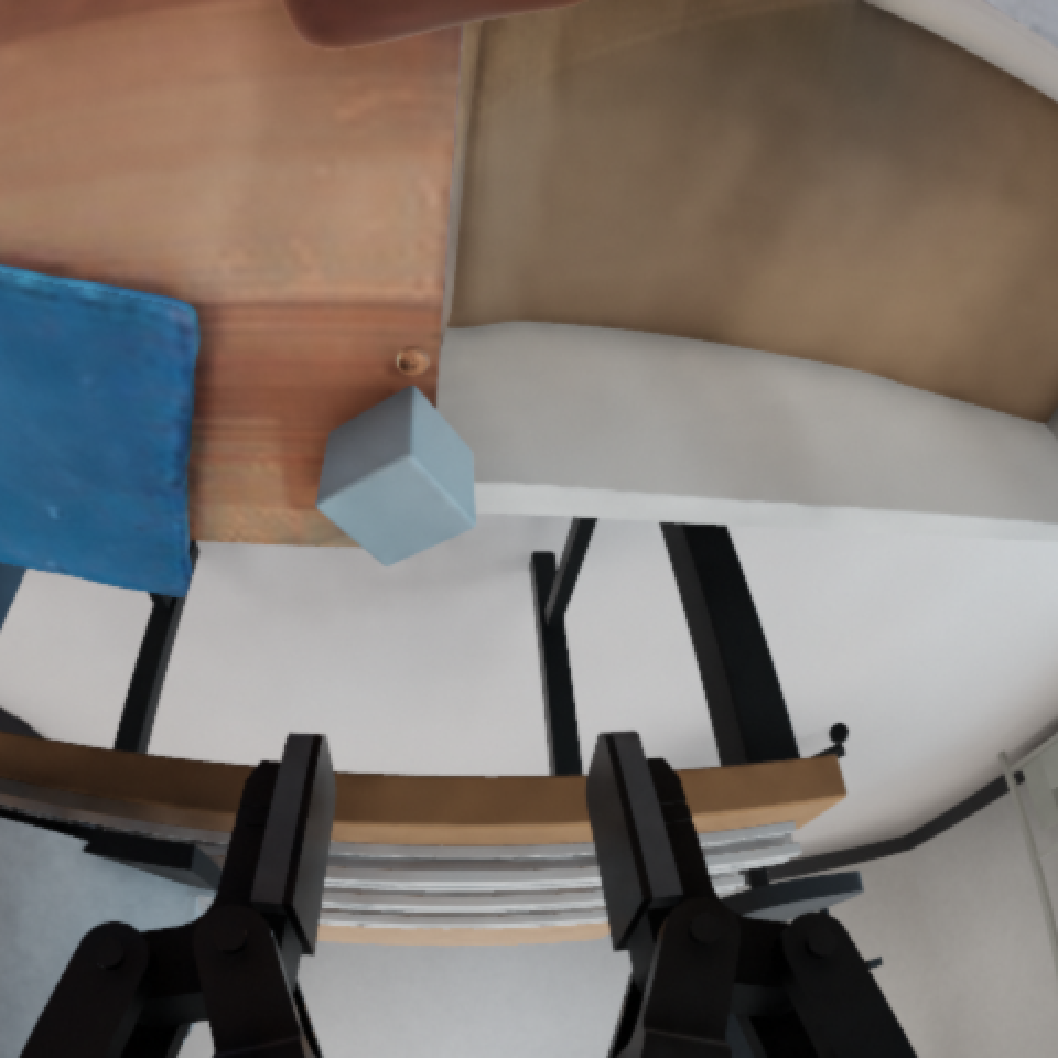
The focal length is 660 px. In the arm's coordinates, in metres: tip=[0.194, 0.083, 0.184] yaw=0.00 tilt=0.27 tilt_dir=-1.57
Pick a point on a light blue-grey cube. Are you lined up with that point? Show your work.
Light blue-grey cube: at (408, 474)
Where the gripper would land: (452, 322)
Error right in the image ≈ -0.010 m
Error up in the image ≈ 0.036 m, ignoring height (the point only appears below the landing spot because of the viewpoint)
Image right, in the arm's axes = (cos(yaw), sin(yaw)) = (cos(0.00), sin(0.00)) = (1.000, 0.000)
Image up, in the arm's axes = (-sin(yaw), cos(yaw)) = (0.000, 1.000)
Move = error right × image right + error up × image up = -0.010 × (1.000, 0.000) + 0.036 × (0.000, 1.000) = (-0.010, 0.036) m
Goal = tip + move = (0.194, 0.083) + (-0.010, 0.036) = (0.184, 0.119) m
Distance to move = √((-0.010)² + 0.036²) = 0.037 m
Lined up (within 0.02 m)? 0.037 ≥ 0.02, so no
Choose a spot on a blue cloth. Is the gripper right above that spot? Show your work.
Blue cloth: at (27, 382)
Where the gripper would land: (452, 322)
Error right in the image ≈ -0.098 m
Error up in the image ≈ 0.049 m, ignoring height (the point only appears below the landing spot because of the viewpoint)
Image right, in the arm's axes = (cos(yaw), sin(yaw)) = (cos(0.00), sin(0.00)) = (1.000, 0.000)
Image up, in the arm's axes = (-sin(yaw), cos(yaw)) = (0.000, 1.000)
Move = error right × image right + error up × image up = -0.098 × (1.000, 0.000) + 0.049 × (0.000, 1.000) = (-0.098, 0.049) m
Goal = tip + move = (0.194, 0.083) + (-0.098, 0.049) = (0.096, 0.132) m
Distance to move = √((-0.098)² + 0.049²) = 0.110 m
Lined up (within 0.02 m)? 0.110 ≥ 0.02, so no
